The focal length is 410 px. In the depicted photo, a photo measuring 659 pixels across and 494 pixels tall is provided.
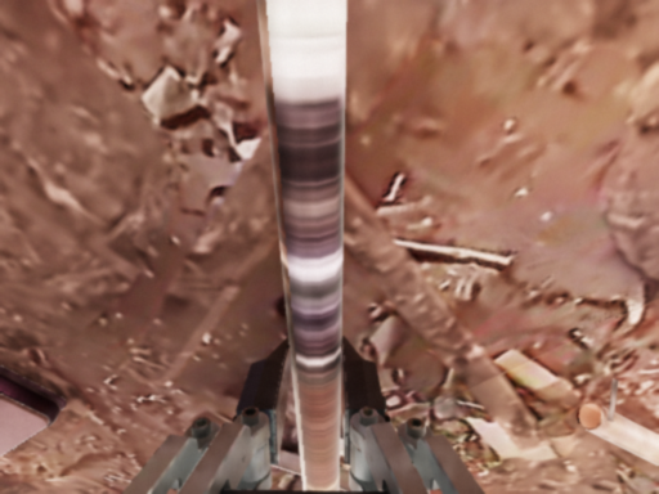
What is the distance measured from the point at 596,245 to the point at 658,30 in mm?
96

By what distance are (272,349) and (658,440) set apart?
0.836 ft

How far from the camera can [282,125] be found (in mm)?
109

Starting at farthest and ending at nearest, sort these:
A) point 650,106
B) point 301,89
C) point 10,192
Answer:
point 10,192
point 650,106
point 301,89

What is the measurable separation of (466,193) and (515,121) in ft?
0.117

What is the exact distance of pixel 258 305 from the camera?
0.226 m

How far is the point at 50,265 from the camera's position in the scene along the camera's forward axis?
0.689 feet

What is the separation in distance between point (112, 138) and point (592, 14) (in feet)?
0.619

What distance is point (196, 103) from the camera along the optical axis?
0.536ft

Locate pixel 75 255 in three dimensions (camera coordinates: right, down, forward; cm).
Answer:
(-12.7, 0.4, 20.6)

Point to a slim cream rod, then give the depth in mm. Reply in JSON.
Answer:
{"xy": [628, 432], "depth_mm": 258}

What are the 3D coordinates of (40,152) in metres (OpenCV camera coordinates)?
(-0.122, -0.040, 0.175)

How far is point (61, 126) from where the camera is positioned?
0.169 metres

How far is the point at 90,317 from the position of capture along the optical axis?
0.231m

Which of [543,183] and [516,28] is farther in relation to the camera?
[543,183]

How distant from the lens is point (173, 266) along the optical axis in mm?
211

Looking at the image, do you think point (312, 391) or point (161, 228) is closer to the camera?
point (312, 391)

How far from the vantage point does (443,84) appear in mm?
159
